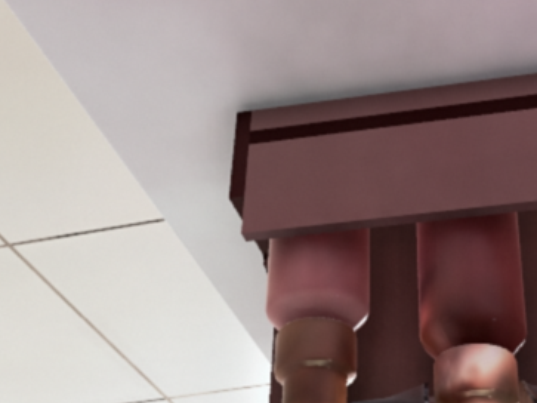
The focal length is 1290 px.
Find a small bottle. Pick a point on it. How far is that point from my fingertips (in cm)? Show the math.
Where the fingertips would meet: at (474, 395), depth ≈ 22.6 cm
Small bottle: at (463, 252), depth ≈ 22.8 cm
Ahead = object depth - fingertip depth = 22.8 - 22.6 = 0.2 cm
Right of the fingertips ≈ -0.2 cm
Down from the fingertips ≈ -2.5 cm
Straight-line distance = √(ahead² + right² + down²) = √(0.2² + (-0.2)² + (-2.5)²) = 2.5 cm
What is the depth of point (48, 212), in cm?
173.5
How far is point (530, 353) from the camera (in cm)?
23.3
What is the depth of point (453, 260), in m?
0.227
